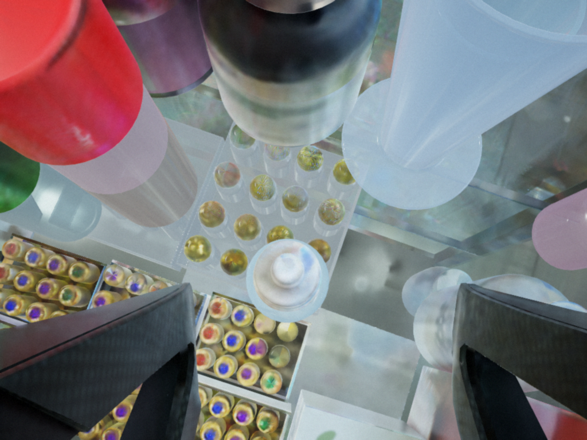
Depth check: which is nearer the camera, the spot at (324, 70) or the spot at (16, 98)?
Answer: the spot at (16, 98)
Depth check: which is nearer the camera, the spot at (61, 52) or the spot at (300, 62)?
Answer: the spot at (61, 52)
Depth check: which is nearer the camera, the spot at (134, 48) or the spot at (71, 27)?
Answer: the spot at (71, 27)
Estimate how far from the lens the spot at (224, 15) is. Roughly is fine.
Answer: about 6 inches
